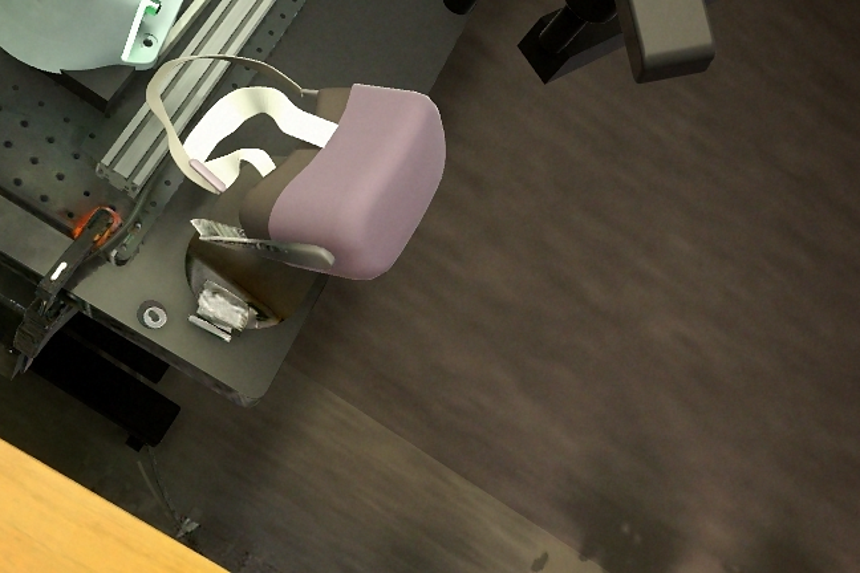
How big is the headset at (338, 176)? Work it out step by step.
True size ≈ 21.6 cm
Edges: (168, 142), (433, 195)
Size in the image = √((433 - 168)² + (195 - 142)²) = 270 px
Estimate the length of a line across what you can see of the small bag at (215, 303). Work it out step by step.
True size ≈ 5.0 cm
Edges: (197, 292), (246, 324)
Size in the image = √((246 - 197)² + (324 - 292)²) = 59 px
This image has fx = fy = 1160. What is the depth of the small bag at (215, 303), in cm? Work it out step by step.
Depth = focal length · true size / size in the image = 1160 · 5.0 / 59 = 98.3 cm
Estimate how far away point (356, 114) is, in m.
0.900
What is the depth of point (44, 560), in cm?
84.8
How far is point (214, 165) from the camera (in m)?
0.933
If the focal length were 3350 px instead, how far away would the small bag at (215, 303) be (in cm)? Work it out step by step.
Depth = focal length · true size / size in the image = 3350 · 5.0 / 59 = 283.9 cm
